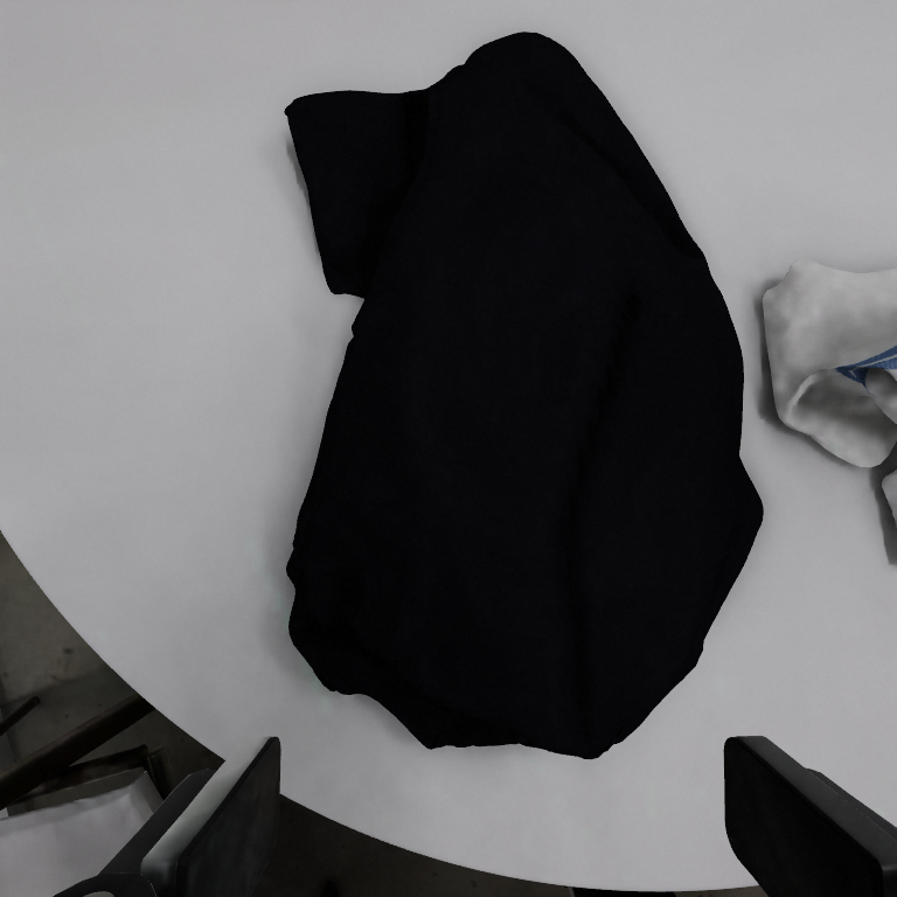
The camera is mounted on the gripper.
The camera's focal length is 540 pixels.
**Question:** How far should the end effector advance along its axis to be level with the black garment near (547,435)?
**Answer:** It's 12.8 cm.

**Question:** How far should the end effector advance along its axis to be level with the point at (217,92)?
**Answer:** It's 18.6 cm.

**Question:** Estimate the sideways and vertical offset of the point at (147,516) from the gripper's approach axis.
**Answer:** It's 18.3 cm to the left and 3.7 cm up.

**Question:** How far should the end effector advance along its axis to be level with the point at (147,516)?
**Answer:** It's 19.2 cm.

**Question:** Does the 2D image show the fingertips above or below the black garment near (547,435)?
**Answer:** In the 2D image, the fingertips are below the black garment near (547,435).

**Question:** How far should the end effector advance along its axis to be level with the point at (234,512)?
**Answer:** It's 19.1 cm.

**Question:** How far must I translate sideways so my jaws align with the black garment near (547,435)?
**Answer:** Something like 3.5 cm to the right.

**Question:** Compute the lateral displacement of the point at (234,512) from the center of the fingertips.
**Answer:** Should be 13.3 cm to the left.

